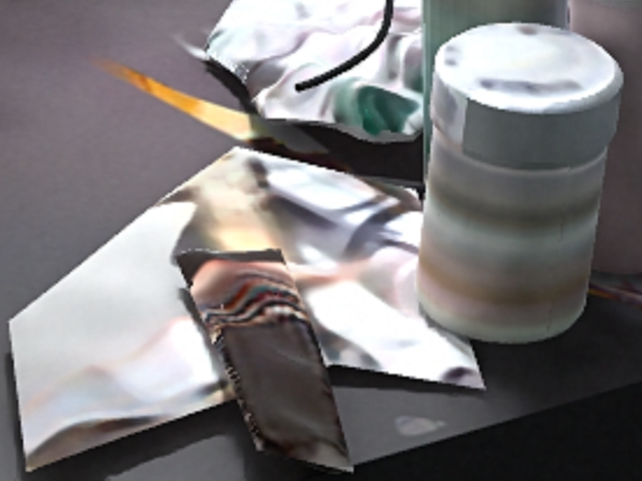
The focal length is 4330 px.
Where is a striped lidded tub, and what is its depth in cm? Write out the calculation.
Location: (480, 280)
Edge pixels: (490, 341), (536, 23)
Size in pixels = √((536 − 490)² + (341 − 23)²) = 321 px
Actual size ≈ 11.1 cm
Distance = focal length × actual size / size in pixels = 4330 × 11.1 / 321 = 149.7 cm
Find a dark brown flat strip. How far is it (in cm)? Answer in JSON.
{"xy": [277, 384], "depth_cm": 144.4}
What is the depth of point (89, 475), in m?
1.425
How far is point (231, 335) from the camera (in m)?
1.467
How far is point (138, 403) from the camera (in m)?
1.446
